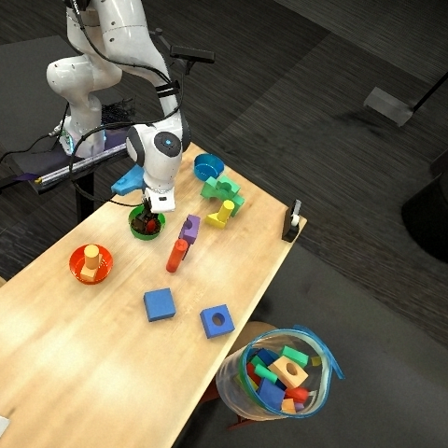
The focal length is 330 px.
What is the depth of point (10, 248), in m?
1.976
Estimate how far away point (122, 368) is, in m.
0.842
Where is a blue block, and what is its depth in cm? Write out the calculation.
Position in the image: (156, 302)
Endpoints: (156, 290), (162, 319)
Apparent size = sqrt((162 - 156)**2 + (319 - 290)**2) = 30 px
True size ~ 8.2 cm
Distance from the camera = focal length * true size / apparent size = 330 * 8.2 / 30 = 90.2 cm
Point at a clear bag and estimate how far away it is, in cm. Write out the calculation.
Position in the image: (293, 369)
Endpoints: (232, 411), (327, 347)
Apparent size = sqrt((327 - 232)**2 + (411 - 347)**2) = 115 px
True size ~ 37.8 cm
Distance from the camera = focal length * true size / apparent size = 330 * 37.8 / 115 = 108.5 cm
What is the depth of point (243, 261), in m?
1.103
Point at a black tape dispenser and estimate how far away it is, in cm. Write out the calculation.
Position in the image: (293, 226)
Endpoints: (288, 242), (295, 199)
Apparent size = sqrt((295 - 288)**2 + (242 - 199)**2) = 44 px
True size ~ 16.8 cm
Distance from the camera = focal length * true size / apparent size = 330 * 16.8 / 44 = 126.0 cm
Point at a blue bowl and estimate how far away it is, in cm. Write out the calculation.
Position in the image: (209, 166)
Endpoints: (194, 167), (223, 167)
Apparent size = 223 - 194 = 29 px
True size ~ 11.7 cm
Distance from the camera = focal length * true size / apparent size = 330 * 11.7 / 29 = 133.1 cm
